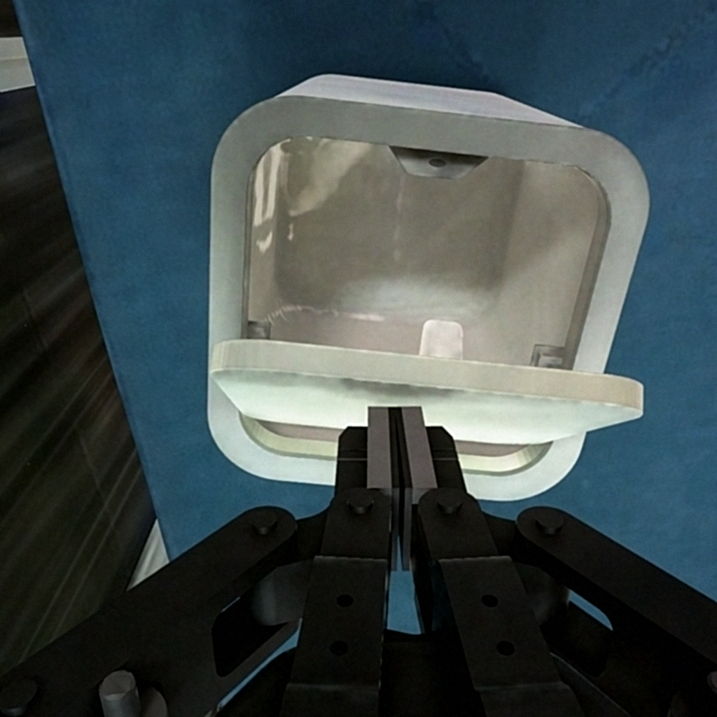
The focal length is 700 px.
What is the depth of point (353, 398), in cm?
19.8
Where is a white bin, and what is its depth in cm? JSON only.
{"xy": [544, 218], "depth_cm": 32.4}
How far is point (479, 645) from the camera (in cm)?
9.9
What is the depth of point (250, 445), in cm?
26.2
